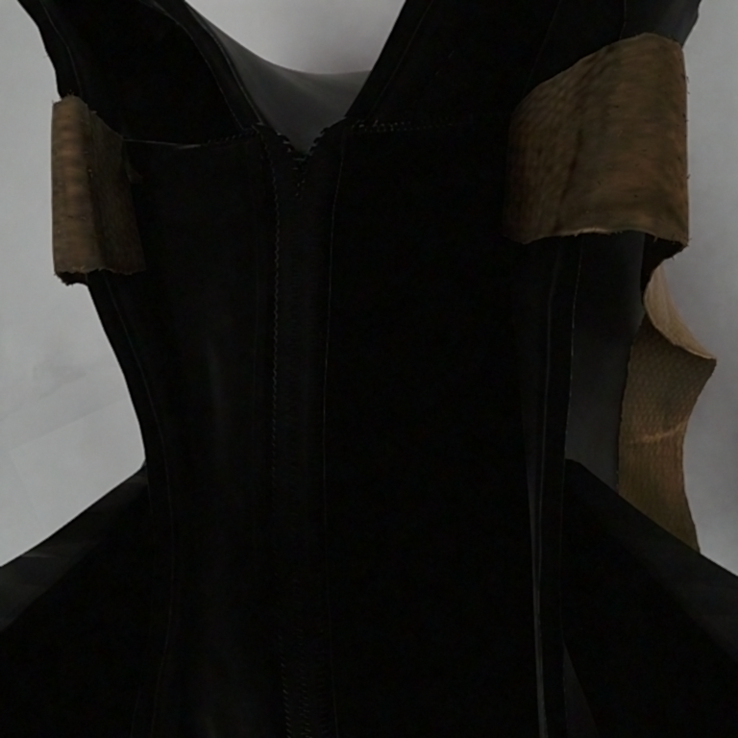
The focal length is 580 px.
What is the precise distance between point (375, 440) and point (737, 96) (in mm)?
247

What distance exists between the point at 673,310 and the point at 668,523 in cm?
9.1

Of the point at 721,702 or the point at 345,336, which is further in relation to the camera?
the point at 345,336

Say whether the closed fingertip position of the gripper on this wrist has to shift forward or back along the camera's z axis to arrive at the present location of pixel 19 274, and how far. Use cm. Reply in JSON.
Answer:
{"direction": "forward", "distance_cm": 22.0}

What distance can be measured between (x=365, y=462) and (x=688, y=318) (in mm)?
224

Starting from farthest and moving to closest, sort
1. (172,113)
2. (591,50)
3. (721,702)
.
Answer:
(172,113), (591,50), (721,702)

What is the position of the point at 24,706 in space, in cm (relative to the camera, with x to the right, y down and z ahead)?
(-4.1, 4.0, 6.9)

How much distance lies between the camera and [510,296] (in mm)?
102

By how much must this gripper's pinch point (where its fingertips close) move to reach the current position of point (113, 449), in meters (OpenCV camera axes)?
(-0.148, 0.021, 0.222)

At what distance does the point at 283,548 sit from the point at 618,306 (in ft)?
0.418

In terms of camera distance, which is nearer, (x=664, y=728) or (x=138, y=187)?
(x=664, y=728)

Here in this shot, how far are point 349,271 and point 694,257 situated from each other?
0.737 feet

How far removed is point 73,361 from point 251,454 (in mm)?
291

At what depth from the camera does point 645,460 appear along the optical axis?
210mm

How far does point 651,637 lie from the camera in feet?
0.246

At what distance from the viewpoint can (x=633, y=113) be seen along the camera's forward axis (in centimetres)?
7.6

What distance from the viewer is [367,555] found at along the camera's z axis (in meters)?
0.091

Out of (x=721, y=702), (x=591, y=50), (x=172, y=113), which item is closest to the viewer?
(x=721, y=702)

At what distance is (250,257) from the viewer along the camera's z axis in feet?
0.300

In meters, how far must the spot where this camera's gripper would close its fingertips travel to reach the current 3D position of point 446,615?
0.030

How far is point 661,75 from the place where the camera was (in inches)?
2.97

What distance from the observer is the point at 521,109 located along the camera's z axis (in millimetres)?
94

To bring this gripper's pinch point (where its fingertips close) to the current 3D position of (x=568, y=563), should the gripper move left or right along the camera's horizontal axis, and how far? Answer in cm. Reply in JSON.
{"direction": "right", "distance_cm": 3.7}

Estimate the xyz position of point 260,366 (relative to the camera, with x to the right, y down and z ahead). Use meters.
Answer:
(-0.017, 0.000, 0.091)

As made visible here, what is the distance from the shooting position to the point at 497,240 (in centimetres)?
10.0

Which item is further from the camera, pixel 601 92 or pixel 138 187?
pixel 138 187

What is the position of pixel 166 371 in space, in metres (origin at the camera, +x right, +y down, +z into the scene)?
(-0.039, 0.000, 0.113)
